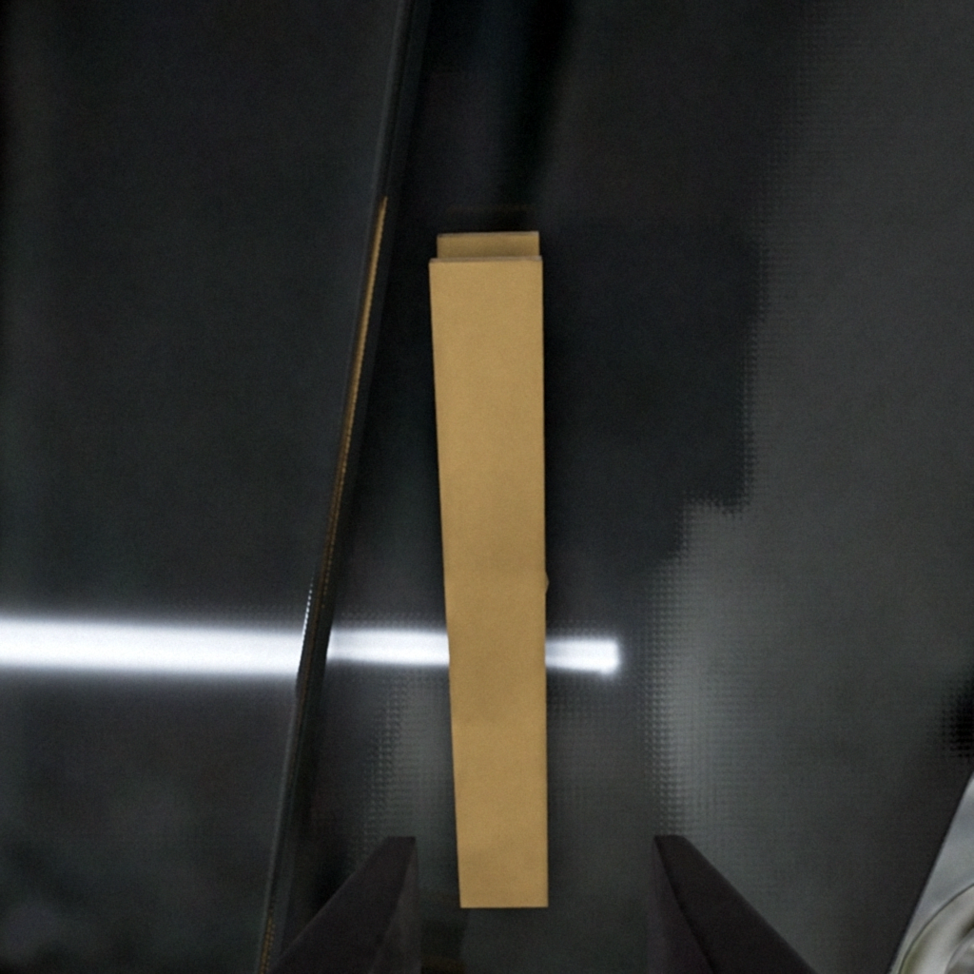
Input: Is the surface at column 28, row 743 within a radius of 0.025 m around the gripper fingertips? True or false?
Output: False
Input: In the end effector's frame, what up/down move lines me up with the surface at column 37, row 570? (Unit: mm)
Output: Up by 26 mm
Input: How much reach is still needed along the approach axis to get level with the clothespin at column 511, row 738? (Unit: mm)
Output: Approx. 20 mm
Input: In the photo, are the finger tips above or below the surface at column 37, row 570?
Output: Below
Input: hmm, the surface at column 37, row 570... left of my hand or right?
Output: Left
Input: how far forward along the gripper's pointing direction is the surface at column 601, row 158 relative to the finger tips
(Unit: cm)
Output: Approx. 3.5 cm
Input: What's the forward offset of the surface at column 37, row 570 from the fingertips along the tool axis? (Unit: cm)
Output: Approx. 1.5 cm
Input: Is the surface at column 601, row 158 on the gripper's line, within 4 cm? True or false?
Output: False
